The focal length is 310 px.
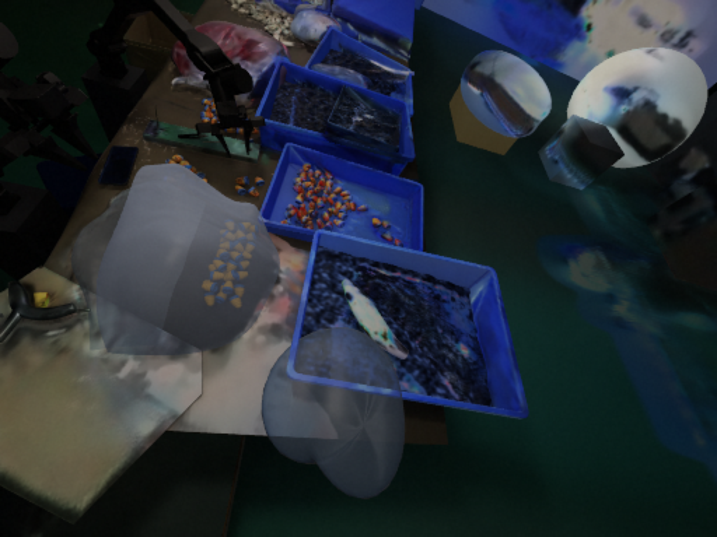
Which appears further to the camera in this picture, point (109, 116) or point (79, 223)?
point (109, 116)

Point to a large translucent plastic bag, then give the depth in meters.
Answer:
[168, 245], 0.614 meters

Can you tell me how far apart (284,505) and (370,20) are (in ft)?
7.547

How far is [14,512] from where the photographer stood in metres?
0.741

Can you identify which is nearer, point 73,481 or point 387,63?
point 73,481

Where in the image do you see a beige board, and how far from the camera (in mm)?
[66, 390], 595 mm

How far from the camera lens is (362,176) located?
1108mm

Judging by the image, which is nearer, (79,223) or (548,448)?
(79,223)

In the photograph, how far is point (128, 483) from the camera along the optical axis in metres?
0.823

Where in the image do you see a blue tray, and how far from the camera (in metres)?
(394, 206), 1.128 metres

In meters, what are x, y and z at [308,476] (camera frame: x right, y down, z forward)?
(-0.198, 0.828, 1.235)

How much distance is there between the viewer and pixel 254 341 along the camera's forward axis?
74.5 cm

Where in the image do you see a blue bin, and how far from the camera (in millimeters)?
[495, 339], 871 millimeters

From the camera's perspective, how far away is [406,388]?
0.758 metres

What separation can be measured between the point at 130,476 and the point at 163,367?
0.433 m

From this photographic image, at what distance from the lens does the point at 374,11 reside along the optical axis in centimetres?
172.4

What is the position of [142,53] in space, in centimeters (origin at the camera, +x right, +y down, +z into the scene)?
(-115.5, -114.7, 165.4)

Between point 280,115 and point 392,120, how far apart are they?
44.1cm

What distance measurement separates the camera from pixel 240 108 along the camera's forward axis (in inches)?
32.55

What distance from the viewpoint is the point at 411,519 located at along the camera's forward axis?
1261mm

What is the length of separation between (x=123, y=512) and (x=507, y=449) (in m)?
1.543
